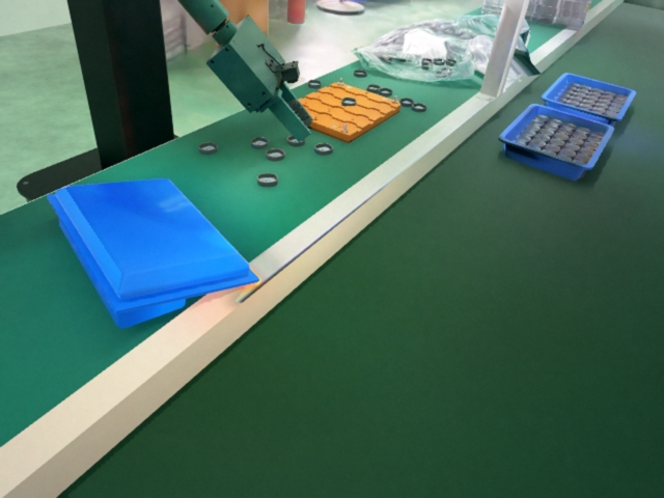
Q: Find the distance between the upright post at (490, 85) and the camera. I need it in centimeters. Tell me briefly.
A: Approximately 104.4 cm.
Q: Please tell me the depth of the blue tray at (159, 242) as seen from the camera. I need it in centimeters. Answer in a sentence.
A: That's 53.3 cm.
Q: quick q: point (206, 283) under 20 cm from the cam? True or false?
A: False.
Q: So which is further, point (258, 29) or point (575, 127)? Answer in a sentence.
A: Point (575, 127), it's more distant.
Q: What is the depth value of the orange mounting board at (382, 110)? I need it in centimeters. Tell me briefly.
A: Looks like 93.3 cm.
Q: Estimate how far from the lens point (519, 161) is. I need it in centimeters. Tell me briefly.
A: Depth: 93.3 cm.
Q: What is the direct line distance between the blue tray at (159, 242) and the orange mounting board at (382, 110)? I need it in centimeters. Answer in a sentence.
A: My estimate is 53.9 cm.
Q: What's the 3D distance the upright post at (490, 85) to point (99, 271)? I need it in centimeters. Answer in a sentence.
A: That's roughly 84.2 cm.
